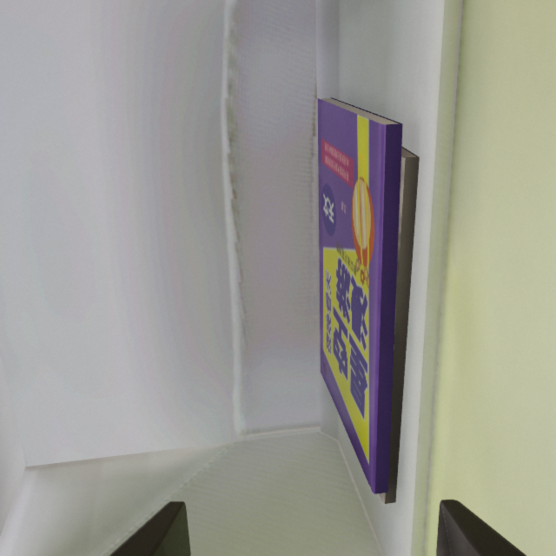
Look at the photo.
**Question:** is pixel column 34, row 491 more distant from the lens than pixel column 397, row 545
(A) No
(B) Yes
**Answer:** B

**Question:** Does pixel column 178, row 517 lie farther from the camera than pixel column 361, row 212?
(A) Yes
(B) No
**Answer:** B

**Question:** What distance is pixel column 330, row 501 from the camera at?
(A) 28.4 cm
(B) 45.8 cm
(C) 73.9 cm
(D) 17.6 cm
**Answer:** B

